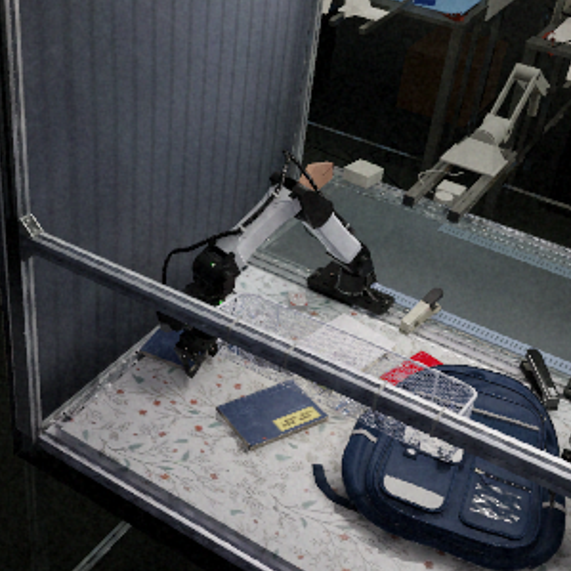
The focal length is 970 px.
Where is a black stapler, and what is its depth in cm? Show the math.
Location: (537, 380)
Opposite edges: (526, 353), (554, 410)
Span in pixels = sqrt((554 - 526)**2 + (410 - 353)**2) = 64 px
Real span ~ 13.4 cm
Depth = focal length * real span / span in pixels = 970 * 13.4 / 64 = 203.1 cm
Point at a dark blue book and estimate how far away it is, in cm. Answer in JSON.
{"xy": [295, 409], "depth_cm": 194.4}
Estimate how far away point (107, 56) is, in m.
1.69
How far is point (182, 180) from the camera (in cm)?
205.6
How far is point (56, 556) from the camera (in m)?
2.59
